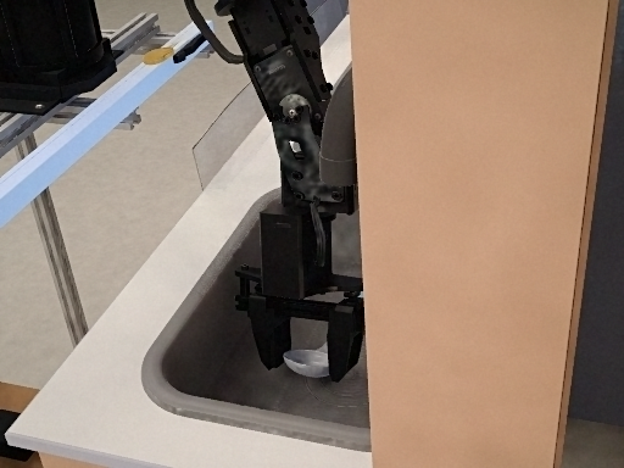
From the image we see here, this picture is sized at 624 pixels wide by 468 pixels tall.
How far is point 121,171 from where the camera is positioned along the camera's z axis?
2140 millimetres

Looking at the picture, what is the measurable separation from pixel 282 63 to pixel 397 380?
221 millimetres

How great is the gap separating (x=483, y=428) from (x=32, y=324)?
56.08 inches

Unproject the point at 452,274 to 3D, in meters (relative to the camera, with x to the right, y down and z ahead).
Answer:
(0.053, 0.015, 0.324)

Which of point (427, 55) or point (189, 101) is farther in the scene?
point (189, 101)

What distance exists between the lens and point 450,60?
0.911 ft

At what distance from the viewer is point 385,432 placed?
383 mm

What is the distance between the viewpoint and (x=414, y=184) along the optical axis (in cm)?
30.7

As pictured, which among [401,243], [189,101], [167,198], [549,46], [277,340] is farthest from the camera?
[189,101]

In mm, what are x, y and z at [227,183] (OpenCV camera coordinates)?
(-66, -39, 669)

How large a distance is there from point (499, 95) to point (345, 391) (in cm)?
32.4

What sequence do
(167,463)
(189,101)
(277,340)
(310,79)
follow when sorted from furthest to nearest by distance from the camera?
(189,101) > (277,340) > (310,79) > (167,463)

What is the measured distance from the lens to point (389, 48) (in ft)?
0.925

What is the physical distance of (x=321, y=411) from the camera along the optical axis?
55.1 cm

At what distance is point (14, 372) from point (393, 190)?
1.372 meters

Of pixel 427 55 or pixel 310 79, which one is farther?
pixel 310 79

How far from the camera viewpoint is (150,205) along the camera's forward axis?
1990 mm

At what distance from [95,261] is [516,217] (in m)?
1.602

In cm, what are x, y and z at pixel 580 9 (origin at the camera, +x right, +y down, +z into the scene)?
(8.0, -6.7, 25.6)

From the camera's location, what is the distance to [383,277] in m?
0.335

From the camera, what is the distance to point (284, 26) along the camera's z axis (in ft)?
1.655

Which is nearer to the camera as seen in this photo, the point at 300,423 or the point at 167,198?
the point at 300,423

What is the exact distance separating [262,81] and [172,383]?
0.613 feet
